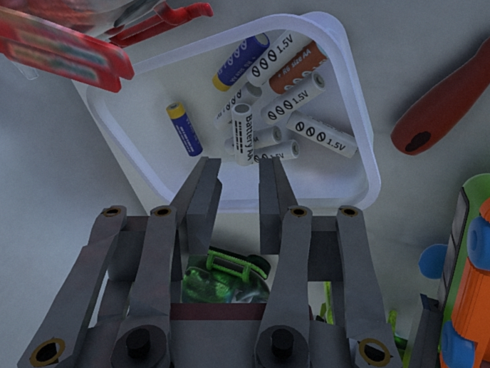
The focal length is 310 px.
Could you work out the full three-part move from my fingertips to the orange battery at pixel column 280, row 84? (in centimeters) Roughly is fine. 2 centimetres right; 5 centimetres up; 3 centimetres forward
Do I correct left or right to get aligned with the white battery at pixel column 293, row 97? Right
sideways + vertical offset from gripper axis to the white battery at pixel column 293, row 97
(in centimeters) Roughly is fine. 3 centimetres right; 4 centimetres up
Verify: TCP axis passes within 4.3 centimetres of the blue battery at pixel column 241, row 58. No
